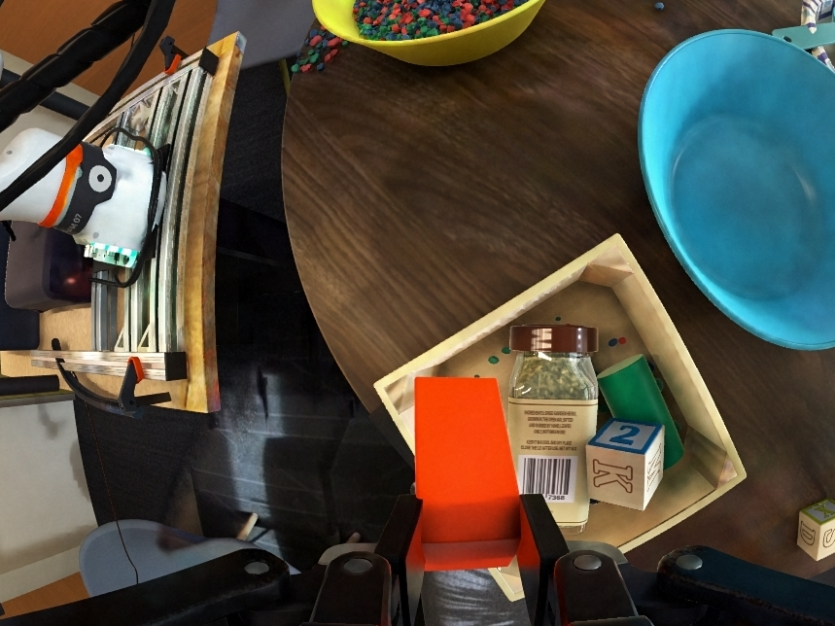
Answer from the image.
- Exercise: find the lateral displacement from the fingertips to the wooden letter block seen at (628,483). (in cm) Count left as positive.
= -7.1
- How far sideways, vertically and forward or back is the blue bowl seen at (766,186) from the tool tip? (in cm) Use signs: + is left and up and forward.
= -19.4, +14.8, +9.0
- Is the gripper to the left of the teal measuring scoop seen at (820,39) in the image? (Y/N)
= Y
